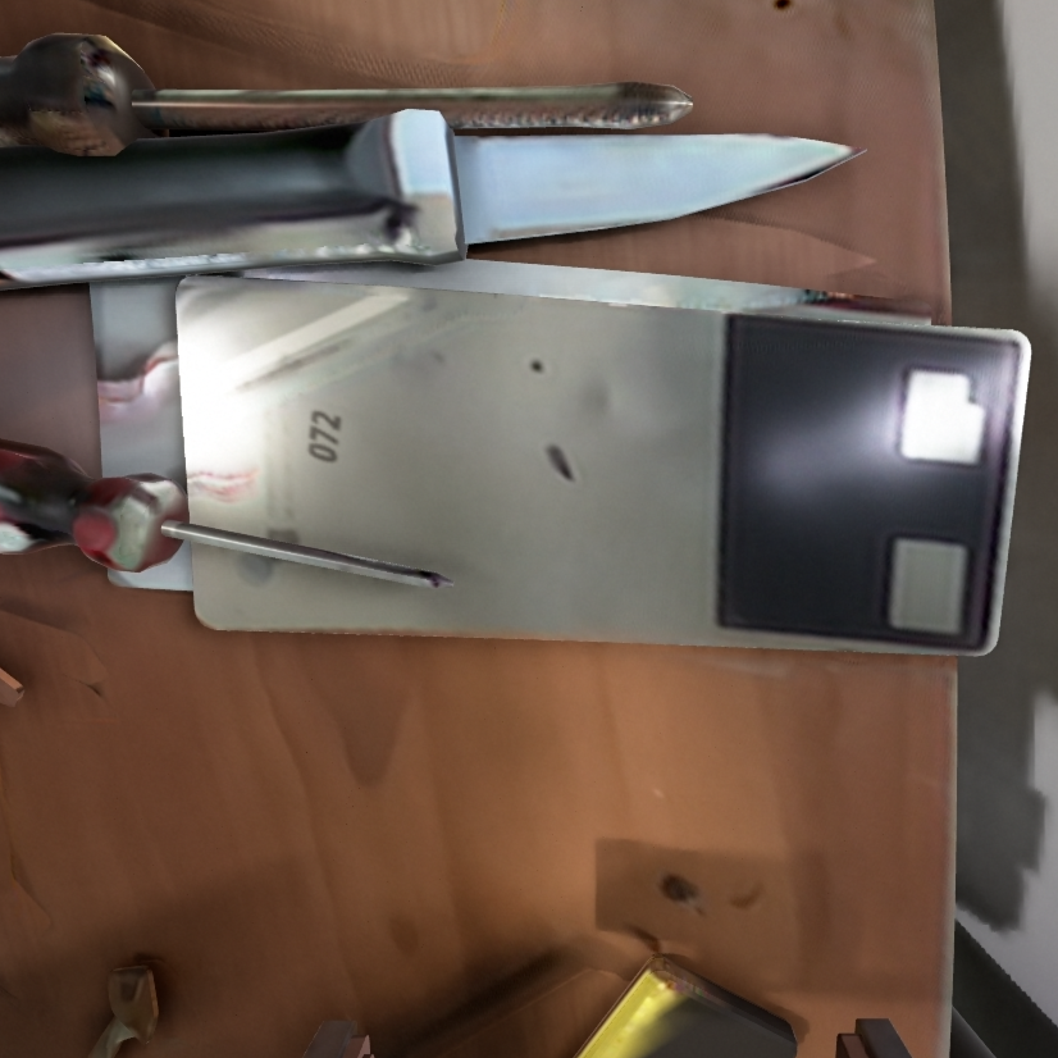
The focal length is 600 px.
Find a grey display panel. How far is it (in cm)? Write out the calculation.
Location: (697, 498)
Endpoints: (184, 450), (1014, 496)
Span in the image = sqrt((1014 - 184)^2 + (496 - 450)^2) = 831 px
Actual span: about 15.7 cm
Distance from the camera = focal length * actual span / span in the image = 600 * 15.7 / 831 = 11.3 cm
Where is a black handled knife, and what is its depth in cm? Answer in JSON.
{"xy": [31, 201], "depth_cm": 9.5}
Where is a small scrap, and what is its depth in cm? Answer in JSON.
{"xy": [131, 1002], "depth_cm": 13.1}
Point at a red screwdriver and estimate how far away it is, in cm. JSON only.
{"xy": [117, 521], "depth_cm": 9.8}
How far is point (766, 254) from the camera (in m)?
0.111
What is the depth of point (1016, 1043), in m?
0.615
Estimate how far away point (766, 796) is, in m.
0.128
